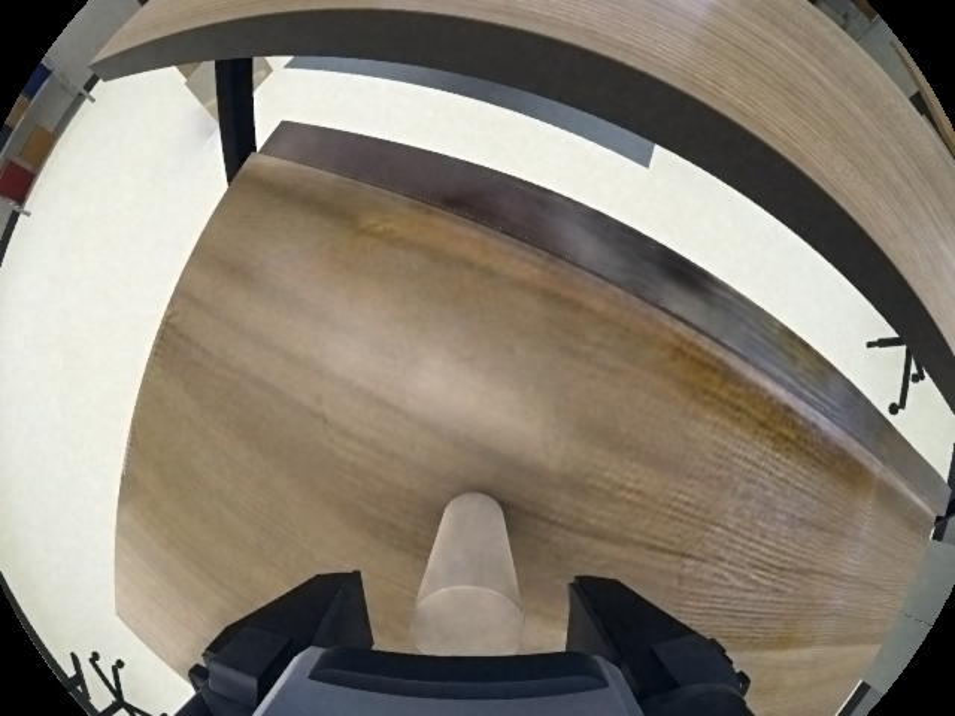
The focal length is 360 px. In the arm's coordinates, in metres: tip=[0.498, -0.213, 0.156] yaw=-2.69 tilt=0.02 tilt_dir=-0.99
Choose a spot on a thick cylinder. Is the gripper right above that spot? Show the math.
Thick cylinder: pixel (478, 563)
Going straight down, the gripper lands at: (472, 517)
Gap right in the image: about 0.003 m
Gap up in the image: about 0.012 m, ignoring height (the point only appears below the landing spot because of the viewpoint)
Image right, in the arm's axes = (cos(yaw), sin(yaw)) = (cos(-2.69), sin(-2.69)) = (-0.900, -0.436)
Image up, in the arm's axes = (-sin(yaw), cos(yaw)) = (0.436, -0.900)
Move = gap right * image right + gap up * image up = 0.003 * (-0.900, -0.436) + 0.012 * (0.436, -0.900) = (0.003, -0.012) m
New position = tip + move = (0.498, -0.213) + (0.003, -0.012) = (0.501, -0.225) m
Length of the move = sqrt(0.003^2 + (-0.012)^2) = 0.012 m
Lined up (within 0.02 m)? 0.012 < 0.02, so yes
